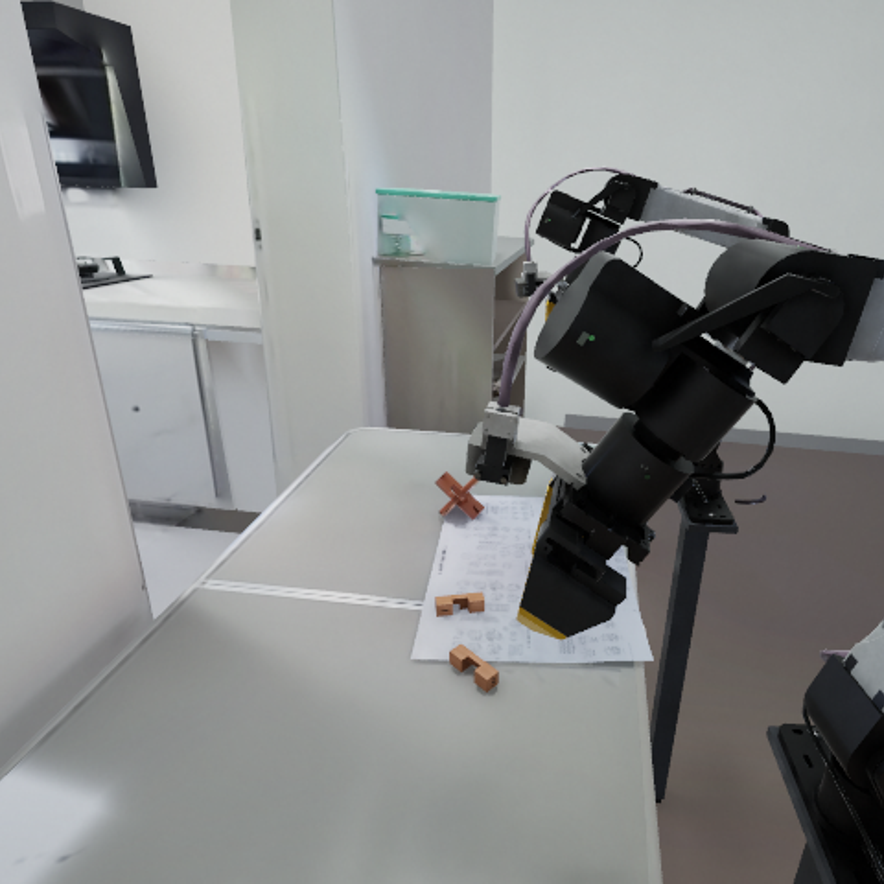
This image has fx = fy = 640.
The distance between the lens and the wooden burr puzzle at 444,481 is 1.05 m.
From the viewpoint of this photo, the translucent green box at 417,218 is 1.62 m away.
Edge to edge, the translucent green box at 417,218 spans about 0.15 m.
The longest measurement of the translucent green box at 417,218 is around 0.30 m.
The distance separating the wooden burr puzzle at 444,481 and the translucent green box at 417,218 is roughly 0.85 m.
